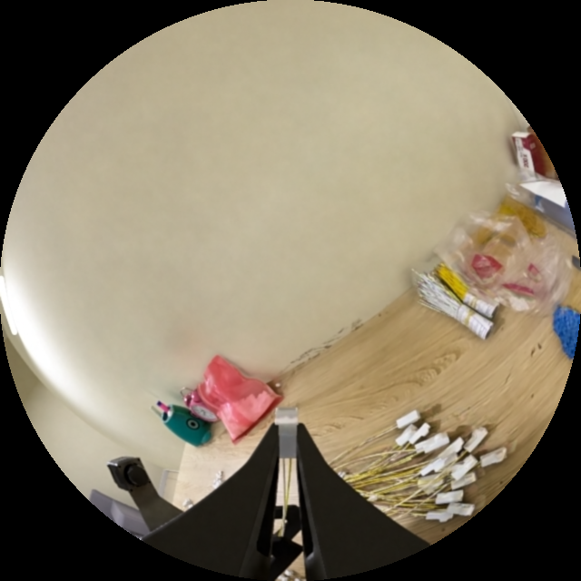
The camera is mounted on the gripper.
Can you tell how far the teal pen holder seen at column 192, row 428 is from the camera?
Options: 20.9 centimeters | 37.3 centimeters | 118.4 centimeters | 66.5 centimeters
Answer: 37.3 centimeters
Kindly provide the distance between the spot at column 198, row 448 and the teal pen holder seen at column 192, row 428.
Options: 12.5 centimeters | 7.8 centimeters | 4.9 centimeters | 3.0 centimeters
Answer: 7.8 centimeters
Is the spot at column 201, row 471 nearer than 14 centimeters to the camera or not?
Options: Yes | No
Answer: No
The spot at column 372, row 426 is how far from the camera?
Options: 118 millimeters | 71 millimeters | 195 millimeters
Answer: 195 millimeters
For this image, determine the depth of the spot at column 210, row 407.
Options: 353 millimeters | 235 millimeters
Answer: 353 millimeters
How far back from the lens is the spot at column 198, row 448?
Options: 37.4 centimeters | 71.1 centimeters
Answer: 37.4 centimeters
